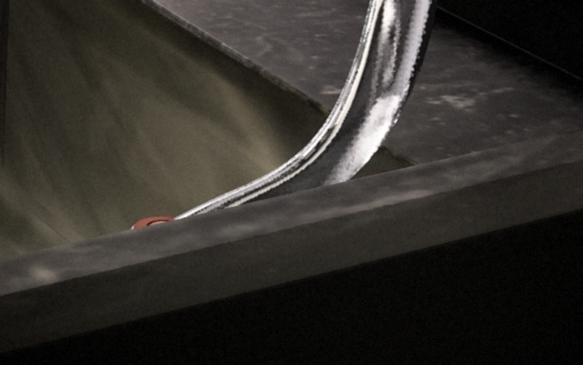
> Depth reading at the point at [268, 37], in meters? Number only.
0.835
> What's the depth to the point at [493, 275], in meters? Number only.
0.454
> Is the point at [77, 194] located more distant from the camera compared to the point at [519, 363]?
Yes
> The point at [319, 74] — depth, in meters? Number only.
0.804
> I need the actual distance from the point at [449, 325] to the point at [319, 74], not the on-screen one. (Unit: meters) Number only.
0.358
